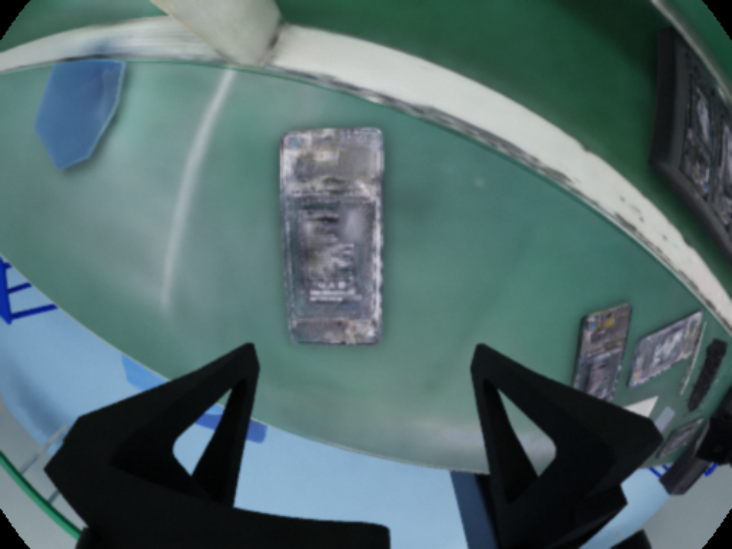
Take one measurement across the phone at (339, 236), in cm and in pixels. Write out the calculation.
Physical span ≈ 7.4 cm
Edges: (282, 236), (382, 236)
Apparent span = 382 − 282 = 100 px
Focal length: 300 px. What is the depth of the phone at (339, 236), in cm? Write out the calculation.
Distance from the camera = focal length × physical span / apparent span = 300 × 7.4 / 100 = 22.2 cm
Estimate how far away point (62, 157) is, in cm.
18.4
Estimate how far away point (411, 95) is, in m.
0.19
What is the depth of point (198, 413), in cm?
6.7
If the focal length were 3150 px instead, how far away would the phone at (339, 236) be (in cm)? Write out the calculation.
Distance from the camera = focal length × physical span / apparent span = 3150 × 7.4 / 100 = 233.1 cm
